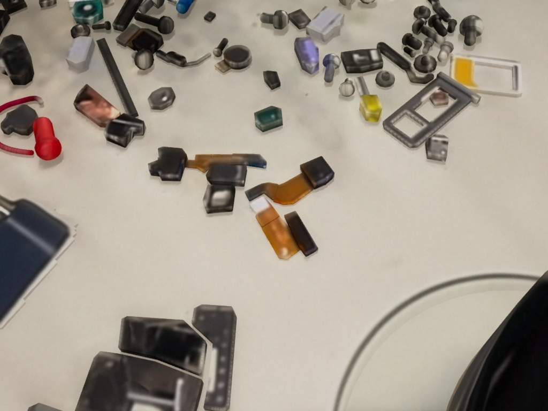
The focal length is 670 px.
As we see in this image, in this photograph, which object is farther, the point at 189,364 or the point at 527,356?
the point at 189,364

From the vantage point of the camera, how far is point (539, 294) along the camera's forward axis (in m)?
0.068

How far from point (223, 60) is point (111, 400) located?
0.134m

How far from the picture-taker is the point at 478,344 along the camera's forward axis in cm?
19.5

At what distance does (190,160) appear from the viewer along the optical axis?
23.6 cm

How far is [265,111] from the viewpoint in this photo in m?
0.242

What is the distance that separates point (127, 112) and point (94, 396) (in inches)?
4.12

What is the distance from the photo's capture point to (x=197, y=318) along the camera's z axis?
0.669ft

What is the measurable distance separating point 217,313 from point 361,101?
9.2 cm

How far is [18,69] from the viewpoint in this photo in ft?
0.842

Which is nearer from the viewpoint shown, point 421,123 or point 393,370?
point 393,370

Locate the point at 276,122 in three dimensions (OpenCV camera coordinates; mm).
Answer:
(1, -30, 239)

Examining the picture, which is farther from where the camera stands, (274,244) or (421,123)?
(421,123)

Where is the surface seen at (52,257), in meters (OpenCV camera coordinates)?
(-0.072, 0.017, 0.218)

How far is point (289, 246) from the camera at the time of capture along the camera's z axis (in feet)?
0.710

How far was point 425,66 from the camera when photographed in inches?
9.87

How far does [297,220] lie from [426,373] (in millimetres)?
63
